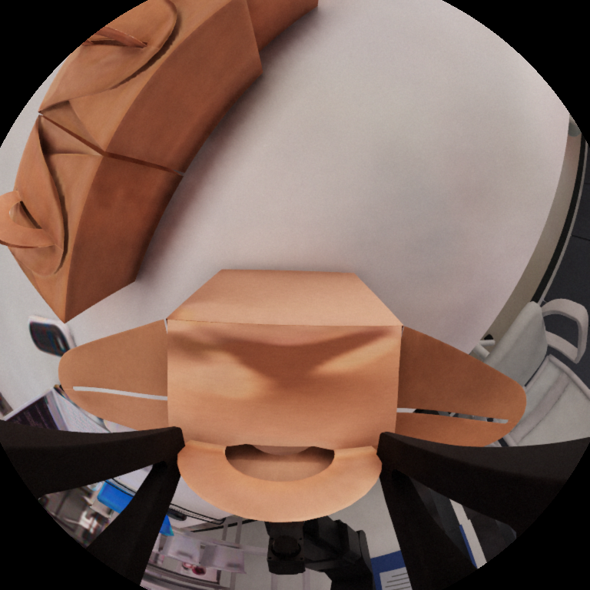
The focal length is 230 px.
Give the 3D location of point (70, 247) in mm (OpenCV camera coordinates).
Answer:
(-107, -22, 69)

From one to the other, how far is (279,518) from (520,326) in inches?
37.43

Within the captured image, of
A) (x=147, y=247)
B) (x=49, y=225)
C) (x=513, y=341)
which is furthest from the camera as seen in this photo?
(x=513, y=341)

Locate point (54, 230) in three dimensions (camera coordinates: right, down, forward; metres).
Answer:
(-0.114, -0.030, 0.060)

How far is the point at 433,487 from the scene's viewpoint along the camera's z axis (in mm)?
30

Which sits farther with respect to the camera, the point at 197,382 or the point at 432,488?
the point at 197,382

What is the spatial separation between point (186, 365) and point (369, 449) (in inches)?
3.02

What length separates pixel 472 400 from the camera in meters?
0.08

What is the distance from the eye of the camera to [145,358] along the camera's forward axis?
3.39 inches

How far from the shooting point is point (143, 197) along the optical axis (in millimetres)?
106

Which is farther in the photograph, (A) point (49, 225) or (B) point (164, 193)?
(B) point (164, 193)

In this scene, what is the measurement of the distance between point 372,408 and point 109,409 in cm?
14.9

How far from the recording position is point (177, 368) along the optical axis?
7.7 cm

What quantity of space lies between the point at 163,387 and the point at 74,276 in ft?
0.25

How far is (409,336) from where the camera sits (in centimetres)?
8.2

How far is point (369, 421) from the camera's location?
7.4 cm

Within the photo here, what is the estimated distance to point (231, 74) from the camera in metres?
0.09
